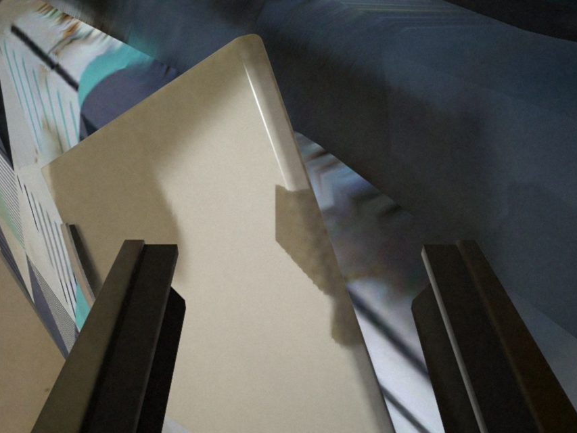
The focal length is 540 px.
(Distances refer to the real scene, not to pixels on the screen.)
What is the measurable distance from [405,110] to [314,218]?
0.226 feet

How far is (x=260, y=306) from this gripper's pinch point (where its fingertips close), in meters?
0.078

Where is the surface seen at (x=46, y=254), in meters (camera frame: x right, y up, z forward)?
(-0.260, -0.040, 0.578)

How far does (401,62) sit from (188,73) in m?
0.084

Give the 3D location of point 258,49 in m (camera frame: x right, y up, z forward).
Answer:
(-0.009, 0.049, 0.158)

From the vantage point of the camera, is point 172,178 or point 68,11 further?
point 68,11

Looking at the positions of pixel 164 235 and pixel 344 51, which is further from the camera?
pixel 164 235

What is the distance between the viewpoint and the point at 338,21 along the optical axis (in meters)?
0.238

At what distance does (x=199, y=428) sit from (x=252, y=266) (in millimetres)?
181

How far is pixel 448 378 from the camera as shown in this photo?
11.0 cm

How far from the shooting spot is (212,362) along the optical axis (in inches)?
10.61

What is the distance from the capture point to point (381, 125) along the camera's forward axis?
21.6 cm

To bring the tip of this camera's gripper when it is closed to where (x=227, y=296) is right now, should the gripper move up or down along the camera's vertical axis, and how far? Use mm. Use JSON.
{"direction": "down", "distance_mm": 21}

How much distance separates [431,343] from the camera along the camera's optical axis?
11.9 centimetres

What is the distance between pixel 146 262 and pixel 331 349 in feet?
0.270

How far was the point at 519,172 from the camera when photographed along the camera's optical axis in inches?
6.82

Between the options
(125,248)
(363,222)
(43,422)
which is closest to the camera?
(43,422)

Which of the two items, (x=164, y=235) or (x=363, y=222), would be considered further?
(x=164, y=235)

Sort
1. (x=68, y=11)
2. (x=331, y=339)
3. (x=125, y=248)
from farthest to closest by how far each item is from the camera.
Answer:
(x=68, y=11), (x=331, y=339), (x=125, y=248)

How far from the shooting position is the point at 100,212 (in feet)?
1.064

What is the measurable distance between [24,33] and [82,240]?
0.503 ft

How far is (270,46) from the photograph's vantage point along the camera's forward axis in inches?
10.17

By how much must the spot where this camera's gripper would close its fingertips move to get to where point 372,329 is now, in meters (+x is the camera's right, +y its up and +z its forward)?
(0.025, -0.025, 0.045)

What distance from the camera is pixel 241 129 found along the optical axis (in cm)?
16.9

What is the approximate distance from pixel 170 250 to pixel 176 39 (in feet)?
0.705

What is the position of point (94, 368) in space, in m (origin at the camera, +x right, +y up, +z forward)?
(-0.033, -0.026, 0.092)

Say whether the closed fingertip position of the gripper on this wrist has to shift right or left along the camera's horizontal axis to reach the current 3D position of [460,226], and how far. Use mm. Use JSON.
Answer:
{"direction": "right", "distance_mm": 56}
